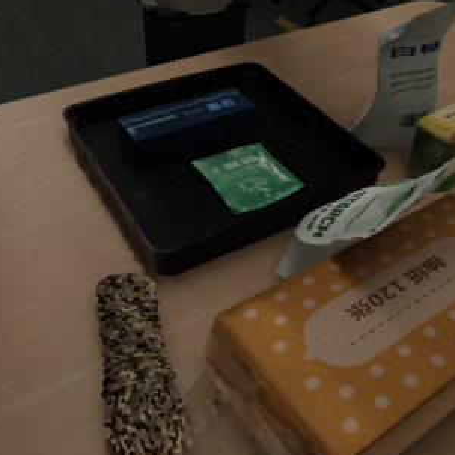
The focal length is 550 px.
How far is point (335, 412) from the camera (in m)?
0.332
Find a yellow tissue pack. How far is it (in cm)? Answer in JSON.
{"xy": [288, 401], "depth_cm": 33.7}
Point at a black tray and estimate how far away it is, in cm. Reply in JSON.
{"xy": [167, 199], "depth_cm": 58.2}
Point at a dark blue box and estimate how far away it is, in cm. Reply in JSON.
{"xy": [174, 137], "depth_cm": 61.2}
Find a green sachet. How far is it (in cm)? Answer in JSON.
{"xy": [244, 192], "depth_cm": 59.0}
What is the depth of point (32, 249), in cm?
52.4
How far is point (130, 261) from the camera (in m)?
0.519
